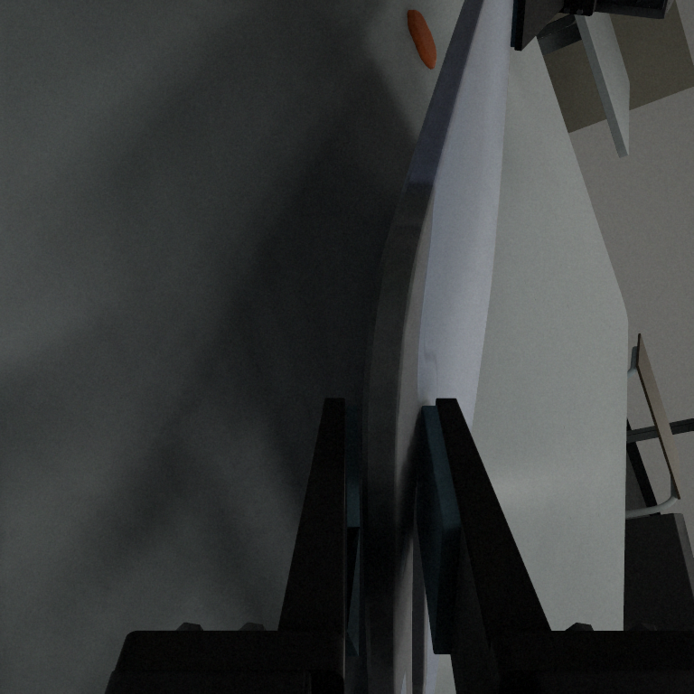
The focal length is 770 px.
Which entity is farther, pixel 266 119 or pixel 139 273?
pixel 266 119

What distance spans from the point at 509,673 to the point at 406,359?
0.052 m

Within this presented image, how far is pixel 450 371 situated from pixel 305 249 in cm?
11.6

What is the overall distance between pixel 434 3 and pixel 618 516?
20.03 inches

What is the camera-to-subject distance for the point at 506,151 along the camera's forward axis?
2.402ft

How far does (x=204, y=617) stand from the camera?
213 millimetres

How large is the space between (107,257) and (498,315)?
0.387 meters

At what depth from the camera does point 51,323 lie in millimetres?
192

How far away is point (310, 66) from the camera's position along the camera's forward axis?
0.374 m

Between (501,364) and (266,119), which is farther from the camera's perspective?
(501,364)

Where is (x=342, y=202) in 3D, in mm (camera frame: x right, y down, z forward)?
(-2, -69, 367)

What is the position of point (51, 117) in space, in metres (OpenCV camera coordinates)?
(-0.081, -0.062, 0.210)

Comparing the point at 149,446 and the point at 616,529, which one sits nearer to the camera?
the point at 149,446

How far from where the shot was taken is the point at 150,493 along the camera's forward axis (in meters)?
0.207

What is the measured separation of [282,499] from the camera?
0.855 feet

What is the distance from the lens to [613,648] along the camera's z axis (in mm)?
93

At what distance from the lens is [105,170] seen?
224 mm
